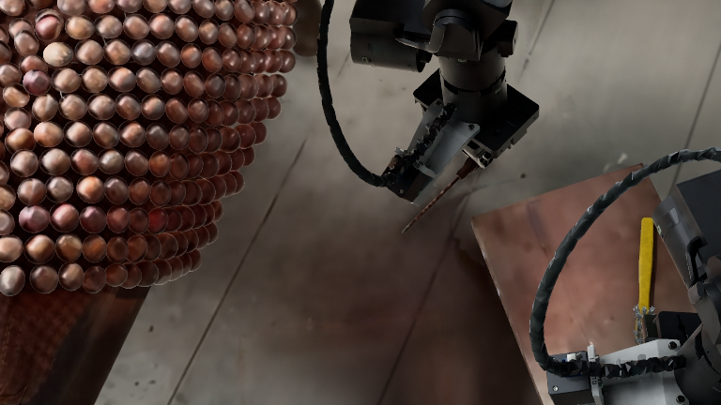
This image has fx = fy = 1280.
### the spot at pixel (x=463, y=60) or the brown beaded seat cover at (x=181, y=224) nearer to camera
the brown beaded seat cover at (x=181, y=224)

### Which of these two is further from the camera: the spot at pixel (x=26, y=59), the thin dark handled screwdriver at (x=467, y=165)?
the thin dark handled screwdriver at (x=467, y=165)

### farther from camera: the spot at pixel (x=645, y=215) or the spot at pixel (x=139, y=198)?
the spot at pixel (x=645, y=215)

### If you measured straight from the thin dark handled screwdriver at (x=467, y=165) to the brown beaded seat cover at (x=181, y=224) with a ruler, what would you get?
about 42.8 centimetres

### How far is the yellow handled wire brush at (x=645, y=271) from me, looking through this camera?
about 106.4 centimetres

